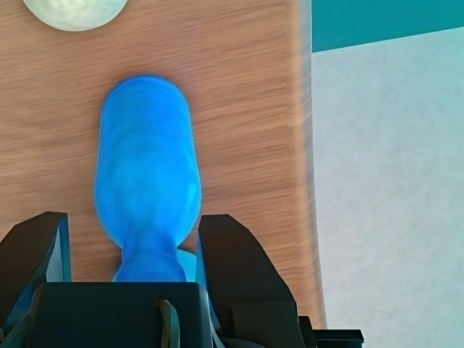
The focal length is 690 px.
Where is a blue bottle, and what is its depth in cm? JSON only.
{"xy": [147, 121], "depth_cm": 21.6}
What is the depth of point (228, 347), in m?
0.124
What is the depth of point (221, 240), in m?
0.165
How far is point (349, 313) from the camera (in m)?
1.226
